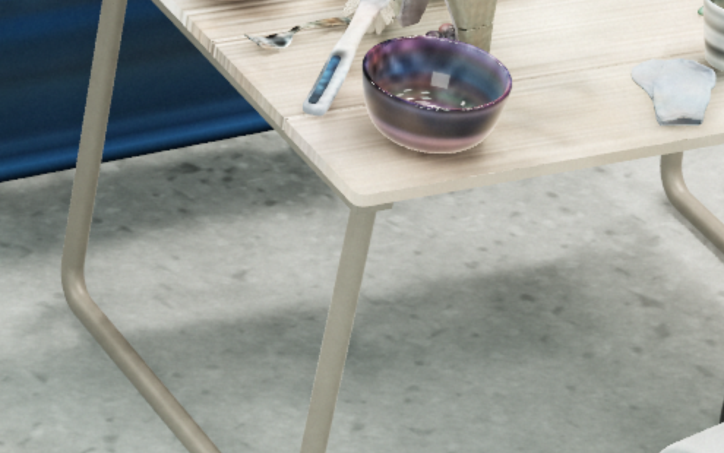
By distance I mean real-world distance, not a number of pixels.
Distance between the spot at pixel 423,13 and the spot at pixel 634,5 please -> As the crow flies, the spot at pixel 423,13 to the spot at pixel 634,5 is 0.22 meters.
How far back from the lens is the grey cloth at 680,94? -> The camera sees the grey cloth at 680,94 at a depth of 4.29 meters.
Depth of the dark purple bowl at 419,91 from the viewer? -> The dark purple bowl at 419,91 has a depth from the camera of 4.21 meters.
